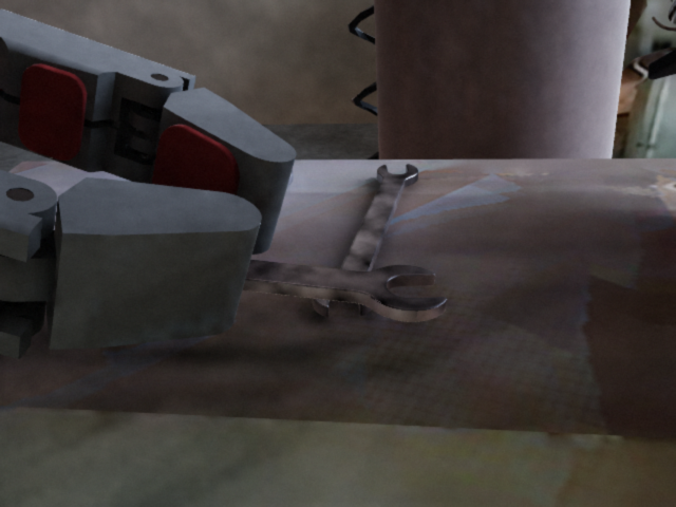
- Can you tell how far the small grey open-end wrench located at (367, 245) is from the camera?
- 0.281 metres.
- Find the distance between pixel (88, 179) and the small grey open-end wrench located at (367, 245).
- 0.118 metres.
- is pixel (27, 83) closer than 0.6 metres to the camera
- Yes.
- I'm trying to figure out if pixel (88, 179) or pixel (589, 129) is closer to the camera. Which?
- Pixel (88, 179).
